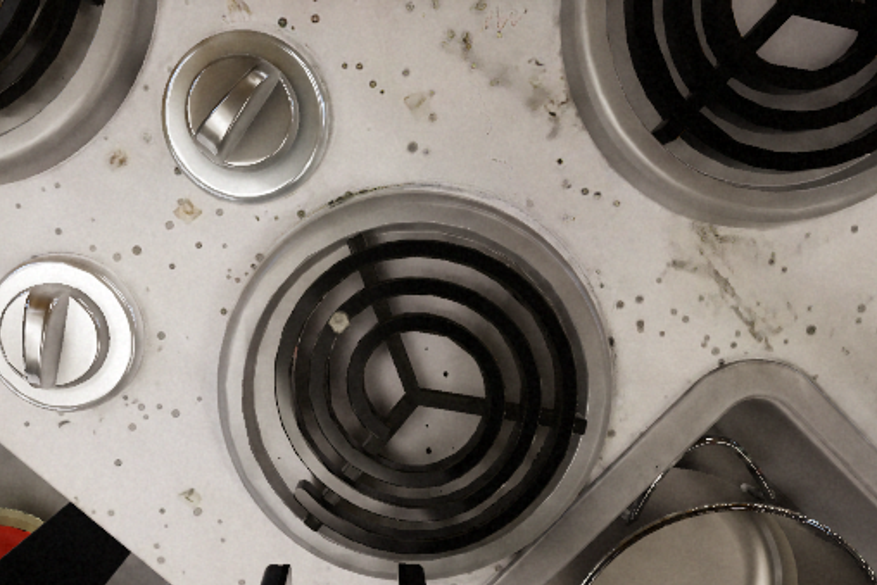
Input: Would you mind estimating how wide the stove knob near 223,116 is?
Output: 3.5 centimetres.
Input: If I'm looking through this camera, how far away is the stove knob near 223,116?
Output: 18.0 centimetres.
